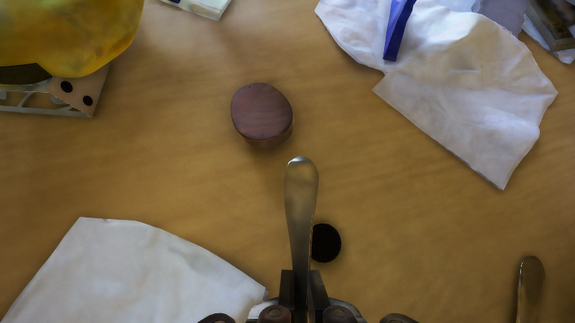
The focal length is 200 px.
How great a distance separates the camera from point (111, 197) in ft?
0.57

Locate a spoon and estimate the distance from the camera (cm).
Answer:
[305,186], 12.8 cm

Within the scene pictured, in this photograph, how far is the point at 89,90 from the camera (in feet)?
0.61

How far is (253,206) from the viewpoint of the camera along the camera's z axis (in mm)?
179

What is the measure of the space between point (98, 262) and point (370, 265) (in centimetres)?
22.2

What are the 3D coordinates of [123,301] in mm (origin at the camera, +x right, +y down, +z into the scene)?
(-125, 107, 150)

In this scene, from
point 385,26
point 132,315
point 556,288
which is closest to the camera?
point 132,315

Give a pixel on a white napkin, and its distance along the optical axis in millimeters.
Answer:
(454, 88), 228 millimeters

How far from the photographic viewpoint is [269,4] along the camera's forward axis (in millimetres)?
248

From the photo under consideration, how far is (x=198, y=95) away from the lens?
0.21 metres

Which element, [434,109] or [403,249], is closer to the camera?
[403,249]

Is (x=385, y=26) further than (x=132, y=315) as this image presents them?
Yes

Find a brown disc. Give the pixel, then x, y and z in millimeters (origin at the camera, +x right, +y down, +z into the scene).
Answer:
[260,124], at (-23, -31, 168)

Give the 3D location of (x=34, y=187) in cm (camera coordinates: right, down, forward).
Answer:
(-22.0, 2.2, 17.2)

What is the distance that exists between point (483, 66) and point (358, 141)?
0.578ft

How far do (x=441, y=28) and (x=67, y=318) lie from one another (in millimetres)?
443

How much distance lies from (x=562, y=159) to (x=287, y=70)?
1.022 feet

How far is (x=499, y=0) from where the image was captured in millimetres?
243

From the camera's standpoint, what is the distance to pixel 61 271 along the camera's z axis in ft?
0.49

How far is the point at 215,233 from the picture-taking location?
170 mm
